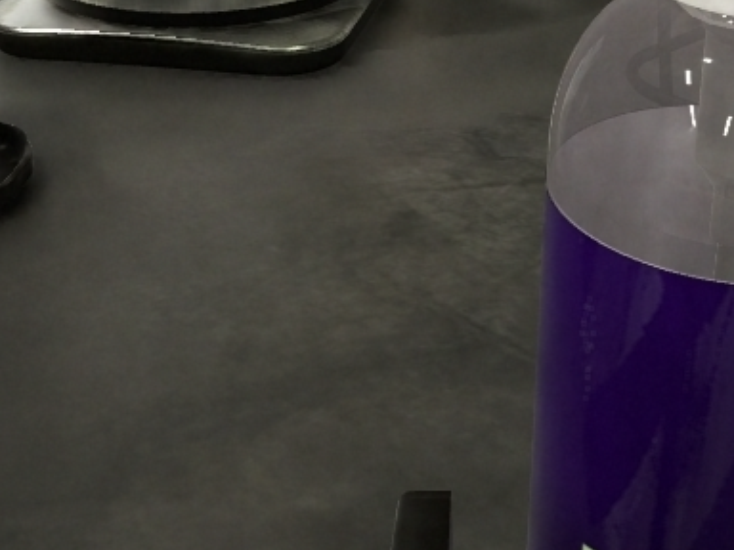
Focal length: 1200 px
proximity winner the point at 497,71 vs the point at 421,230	the point at 421,230
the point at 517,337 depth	14 in
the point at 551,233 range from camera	6 in
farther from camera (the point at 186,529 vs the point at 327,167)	the point at 327,167
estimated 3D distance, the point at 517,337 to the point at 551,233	8 in
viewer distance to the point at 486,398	13 in
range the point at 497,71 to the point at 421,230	6 in
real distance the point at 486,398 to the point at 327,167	6 in
